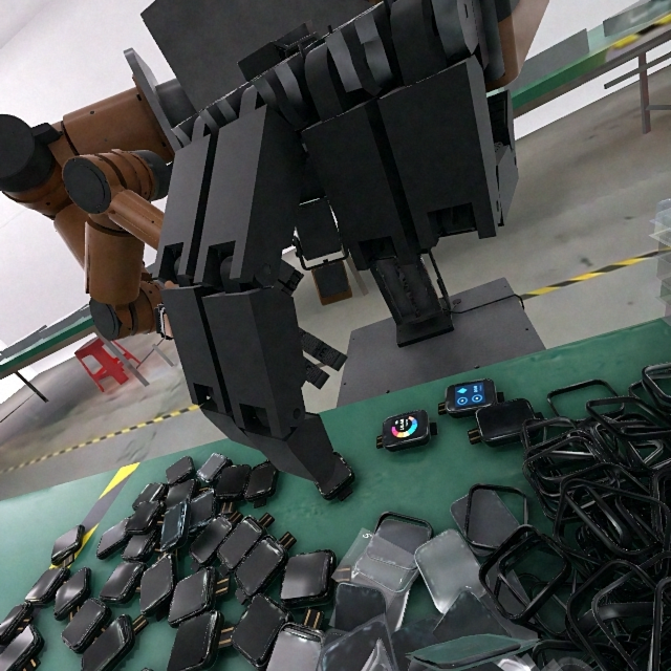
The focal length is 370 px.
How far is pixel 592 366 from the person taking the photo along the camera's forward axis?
1.006ft

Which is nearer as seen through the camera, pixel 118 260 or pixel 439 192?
pixel 439 192

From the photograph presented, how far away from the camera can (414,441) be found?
0.315 m

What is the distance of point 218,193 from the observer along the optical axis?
0.127 meters

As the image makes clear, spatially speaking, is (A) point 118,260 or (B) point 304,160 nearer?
(B) point 304,160

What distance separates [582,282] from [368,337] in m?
1.048

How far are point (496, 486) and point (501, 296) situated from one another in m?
0.928

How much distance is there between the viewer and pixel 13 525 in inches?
22.41

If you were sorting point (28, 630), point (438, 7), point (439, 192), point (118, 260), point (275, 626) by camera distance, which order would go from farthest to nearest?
point (118, 260)
point (28, 630)
point (275, 626)
point (439, 192)
point (438, 7)

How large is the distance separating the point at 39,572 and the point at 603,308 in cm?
173.5

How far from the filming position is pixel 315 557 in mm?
272

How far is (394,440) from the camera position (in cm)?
32.5

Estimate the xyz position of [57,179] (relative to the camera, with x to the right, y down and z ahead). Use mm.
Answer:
(-515, -288, 687)

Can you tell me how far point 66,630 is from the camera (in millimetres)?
329

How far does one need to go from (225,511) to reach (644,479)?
335 millimetres

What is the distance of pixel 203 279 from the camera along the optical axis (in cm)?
12.4

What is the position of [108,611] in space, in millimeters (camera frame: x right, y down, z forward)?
(-201, 245, 329)

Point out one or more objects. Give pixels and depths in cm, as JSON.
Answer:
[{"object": "grey clear cover", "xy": [449, 569], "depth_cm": 22.4}]
